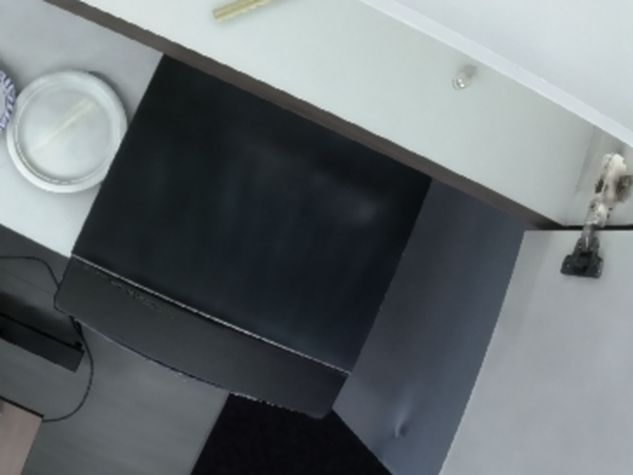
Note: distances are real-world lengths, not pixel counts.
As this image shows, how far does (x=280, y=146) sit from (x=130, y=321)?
0.273 meters

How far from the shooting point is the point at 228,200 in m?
0.775

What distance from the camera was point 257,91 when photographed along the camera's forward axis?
607mm

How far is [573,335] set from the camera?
21.57 inches

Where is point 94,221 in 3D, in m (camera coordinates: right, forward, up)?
(-0.257, 0.742, 0.016)

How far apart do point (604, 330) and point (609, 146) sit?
0.194 metres

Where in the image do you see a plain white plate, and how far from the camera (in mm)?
(65, 123), 1150 mm

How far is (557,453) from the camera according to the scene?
1.665 ft

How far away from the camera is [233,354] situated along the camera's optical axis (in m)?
0.785

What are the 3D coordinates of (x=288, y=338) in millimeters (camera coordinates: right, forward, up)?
(-32, 794, -122)

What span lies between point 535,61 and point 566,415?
0.307m

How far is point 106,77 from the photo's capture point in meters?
1.167

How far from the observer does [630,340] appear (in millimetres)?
473

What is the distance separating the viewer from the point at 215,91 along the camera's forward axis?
76.8 cm

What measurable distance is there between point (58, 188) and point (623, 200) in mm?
940
